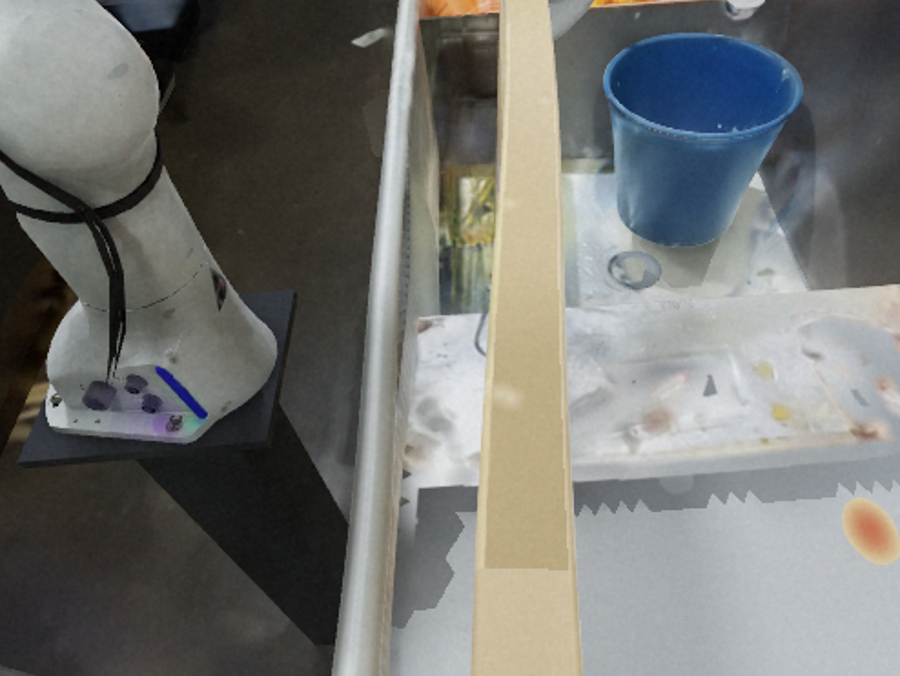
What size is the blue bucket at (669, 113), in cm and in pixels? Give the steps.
Physical size: about 33.8 cm
Edge pixels: (623, 224), (731, 36)
Size in pixels = sqrt((731 - 623)^2 + (224 - 36)^2) = 217 px
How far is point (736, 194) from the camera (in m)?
1.082
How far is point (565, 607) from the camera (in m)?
0.131
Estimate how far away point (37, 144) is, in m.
0.386
